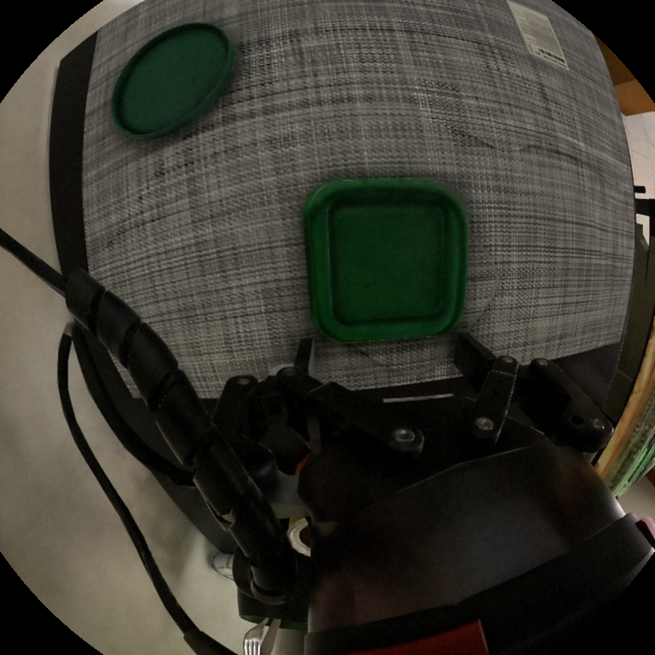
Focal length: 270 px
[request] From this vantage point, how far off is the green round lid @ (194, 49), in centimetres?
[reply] 8.9 cm
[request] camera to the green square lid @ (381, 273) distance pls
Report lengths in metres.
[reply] 0.139 m
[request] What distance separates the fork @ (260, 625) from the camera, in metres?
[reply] 0.152 m
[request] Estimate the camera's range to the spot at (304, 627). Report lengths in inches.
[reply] 6.3 in
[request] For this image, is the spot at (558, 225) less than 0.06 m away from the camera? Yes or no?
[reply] no
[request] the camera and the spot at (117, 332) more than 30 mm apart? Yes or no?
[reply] yes
